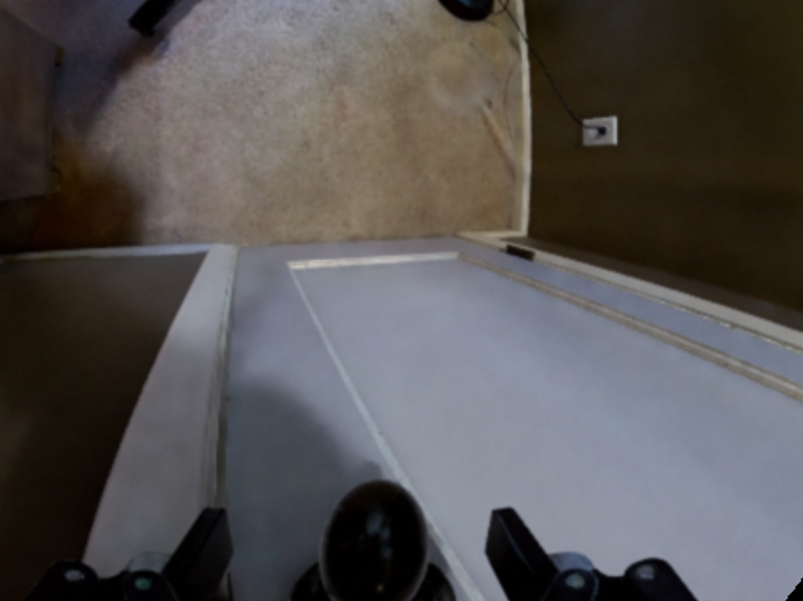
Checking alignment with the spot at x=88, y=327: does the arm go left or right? left
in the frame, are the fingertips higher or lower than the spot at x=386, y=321 lower
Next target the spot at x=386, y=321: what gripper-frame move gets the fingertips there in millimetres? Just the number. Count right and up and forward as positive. +35, +20, +365
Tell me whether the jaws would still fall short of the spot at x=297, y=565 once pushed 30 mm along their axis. no
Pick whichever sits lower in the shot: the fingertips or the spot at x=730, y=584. the spot at x=730, y=584
